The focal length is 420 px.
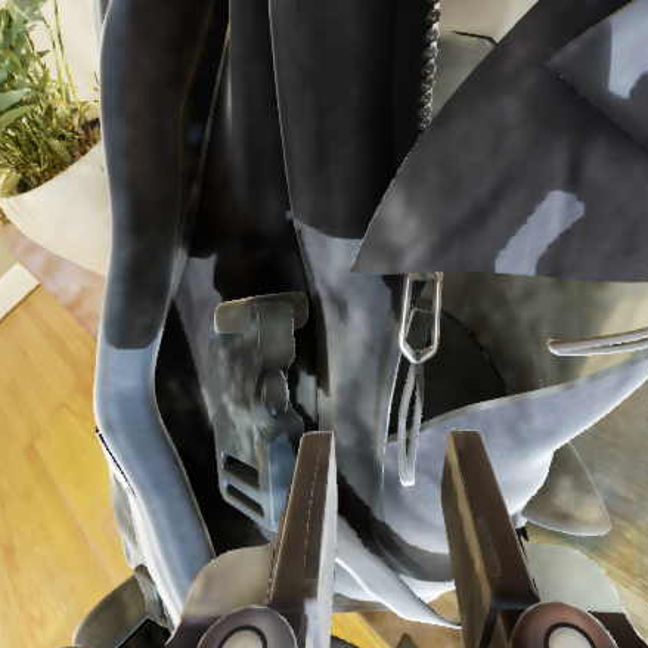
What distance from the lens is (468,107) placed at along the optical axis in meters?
0.065

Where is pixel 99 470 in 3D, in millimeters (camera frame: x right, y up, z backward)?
(-807, -546, -1583)

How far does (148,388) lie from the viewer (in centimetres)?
10.0

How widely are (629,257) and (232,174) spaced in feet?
0.248

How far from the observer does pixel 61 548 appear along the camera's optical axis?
143.6 centimetres

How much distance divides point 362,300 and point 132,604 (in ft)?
0.515

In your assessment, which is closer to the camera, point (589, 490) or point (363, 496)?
point (363, 496)

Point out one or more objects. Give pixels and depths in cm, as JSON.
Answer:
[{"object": "green potted plant", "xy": [31, 148], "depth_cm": 49.9}]

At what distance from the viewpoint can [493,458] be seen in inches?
4.31

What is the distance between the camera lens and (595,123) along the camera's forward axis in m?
0.063

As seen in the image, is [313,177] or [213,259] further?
[213,259]

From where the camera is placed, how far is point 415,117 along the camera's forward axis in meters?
0.065

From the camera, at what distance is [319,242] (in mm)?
92

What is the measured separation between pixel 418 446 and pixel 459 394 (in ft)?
0.712

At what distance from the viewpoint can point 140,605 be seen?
0.160 metres

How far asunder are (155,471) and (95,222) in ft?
1.403

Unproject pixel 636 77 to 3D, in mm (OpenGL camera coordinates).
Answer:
(42, 33, -57)

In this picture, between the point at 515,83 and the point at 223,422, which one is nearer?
the point at 515,83
